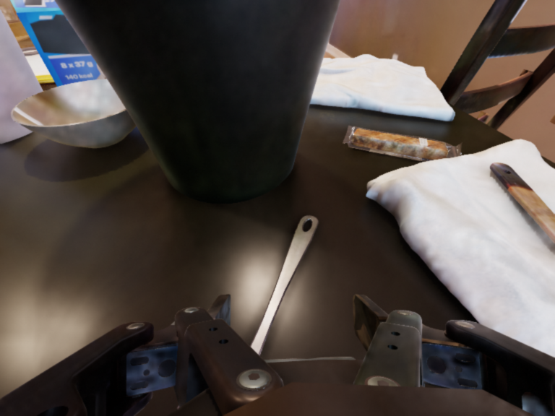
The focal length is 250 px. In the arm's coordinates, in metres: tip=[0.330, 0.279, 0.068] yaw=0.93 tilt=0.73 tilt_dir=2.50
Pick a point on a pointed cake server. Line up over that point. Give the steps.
Pointed cake server: at (267, 319)
Going straight down, the gripper lands at: (288, 339)
Offset right in the image ≈ -0.015 m
Offset up in the image ≈ 0.012 m
Image right, in the arm's axes = (cos(yaw), sin(yaw)) = (cos(0.93), sin(0.93)) = (0.598, 0.802)
Image up, in the arm's axes = (-sin(yaw), cos(yaw)) = (-0.802, 0.598)
Move = offset right · image right + offset up · image up = -0.015 · (0.598, 0.802) + 0.012 · (-0.802, 0.598) = (-0.019, -0.005) m
Target = tip + move = (0.330, 0.279) + (-0.019, -0.005) = (0.311, 0.274) m
Distance to move = √((-0.019)² + (-0.005)²) = 0.01965 m
Already lined up (within 0.02 m)? 0.01965 < 0.02, so yes
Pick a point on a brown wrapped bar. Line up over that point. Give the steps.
Brown wrapped bar: at (420, 147)
Going straight down, the gripper lands at: (288, 339)
Offset right in the image ≈ 0.184 m
Offset up in the image ≈ 0.232 m
Image right, in the arm's axes = (cos(yaw), sin(yaw)) = (cos(0.93), sin(0.93)) = (0.598, 0.802)
Image up, in the arm's axes = (-sin(yaw), cos(yaw)) = (-0.802, 0.598)
Move = offset right · image right + offset up · image up = 0.184 · (0.598, 0.802) + 0.232 · (-0.802, 0.598) = (-0.076, 0.286) m
Target = tip + move = (0.330, 0.279) + (-0.076, 0.286) = (0.254, 0.565) m
Distance to move = √((-0.076)² + 0.286²) = 0.296 m
Already lined up (within 0.02 m)? 0.296 ≥ 0.02, so no
